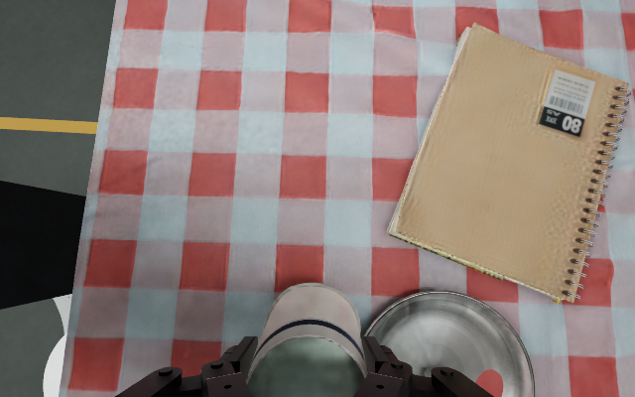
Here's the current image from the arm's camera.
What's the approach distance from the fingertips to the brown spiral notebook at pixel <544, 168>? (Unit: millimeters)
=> Approximately 69 mm.
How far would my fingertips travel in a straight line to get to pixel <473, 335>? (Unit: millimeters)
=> Roughly 155 mm.
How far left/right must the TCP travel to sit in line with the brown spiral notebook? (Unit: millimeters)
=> 199 mm right, more or less.
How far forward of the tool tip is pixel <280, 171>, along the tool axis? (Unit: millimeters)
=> Something like 80 mm.
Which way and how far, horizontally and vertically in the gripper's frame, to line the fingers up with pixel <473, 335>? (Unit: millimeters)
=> Go 133 mm right and 14 mm down.
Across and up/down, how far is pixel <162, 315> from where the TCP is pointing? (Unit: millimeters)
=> Adjust 126 mm left and 2 mm up.
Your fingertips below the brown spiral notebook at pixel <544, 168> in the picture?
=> Yes.
